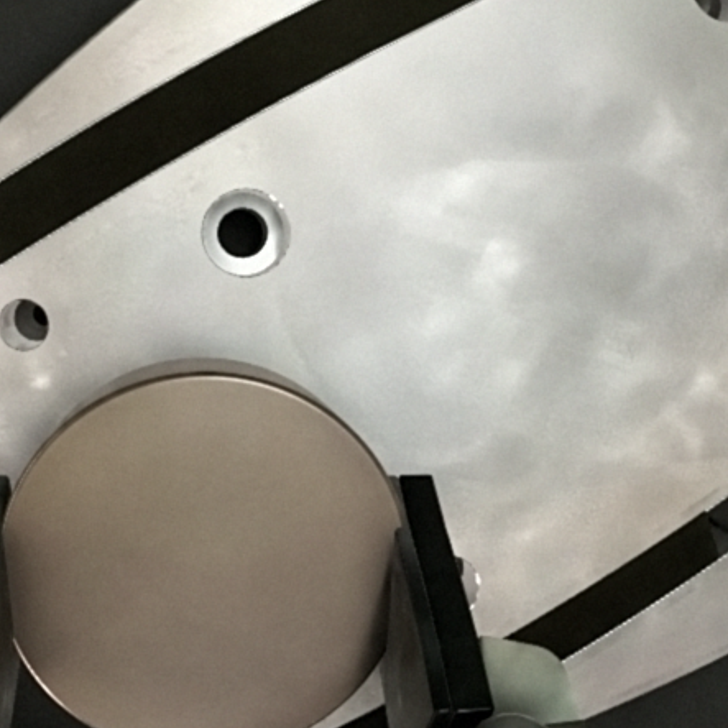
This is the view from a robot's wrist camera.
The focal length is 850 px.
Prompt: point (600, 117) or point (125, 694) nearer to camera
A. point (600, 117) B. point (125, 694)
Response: B.

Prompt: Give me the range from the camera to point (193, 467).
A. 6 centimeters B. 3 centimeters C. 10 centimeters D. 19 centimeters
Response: C.

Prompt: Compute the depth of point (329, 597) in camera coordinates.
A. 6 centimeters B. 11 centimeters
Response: B.

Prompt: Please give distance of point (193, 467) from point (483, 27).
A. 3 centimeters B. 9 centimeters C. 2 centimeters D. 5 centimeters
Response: B.

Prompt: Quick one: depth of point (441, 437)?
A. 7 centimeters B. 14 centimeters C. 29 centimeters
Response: B.

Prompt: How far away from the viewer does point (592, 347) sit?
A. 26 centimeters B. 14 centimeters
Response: B.

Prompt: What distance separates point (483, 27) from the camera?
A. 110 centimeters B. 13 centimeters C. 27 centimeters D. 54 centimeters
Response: B.

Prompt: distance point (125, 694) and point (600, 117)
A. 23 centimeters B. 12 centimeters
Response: B.

